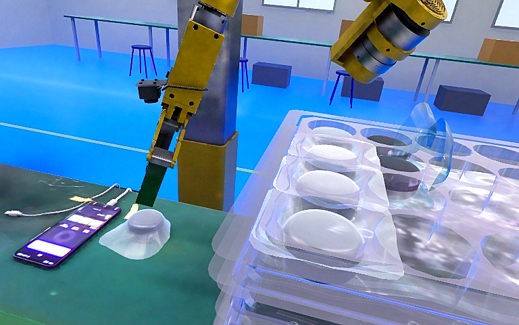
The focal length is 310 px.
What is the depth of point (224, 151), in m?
0.939
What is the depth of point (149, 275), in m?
0.445
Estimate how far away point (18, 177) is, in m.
0.646
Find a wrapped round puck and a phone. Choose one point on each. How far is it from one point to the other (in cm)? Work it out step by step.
Wrapped round puck: at (136, 242), depth ≈ 48.3 cm
Phone: at (86, 221), depth ≈ 52.8 cm
Difference across the image ≈ 10.4 cm
Depth difference = 52.8 - 48.3 = 4.5 cm
Straight-line distance = √(difference across the image² + depth difference²) = √(10.4² + 4.5²) = 11.3 cm
